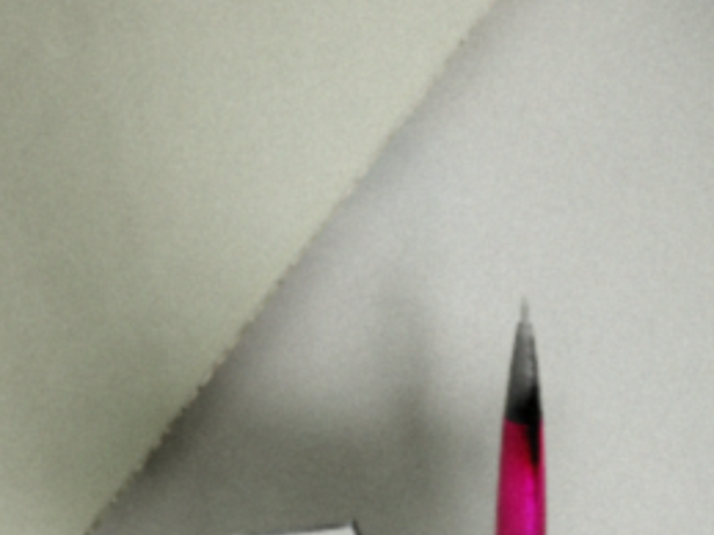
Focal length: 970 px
Operator: distance camera the pink pen at (527, 525)
Tell me briefly.
Robot: About 15.7 cm.
Operator: What's the distance to the spot at (646, 318) from the camera position? Tell me briefly.
Robot: Looks like 22.8 cm.
Operator: Give me the depth of the spot at (390, 4). Tell me briefly.
Robot: Close to 18.3 cm.
Operator: Looking at this photo, what's the depth of the spot at (235, 299)? Answer in a sentence.
Robot: It's about 21.6 cm away.
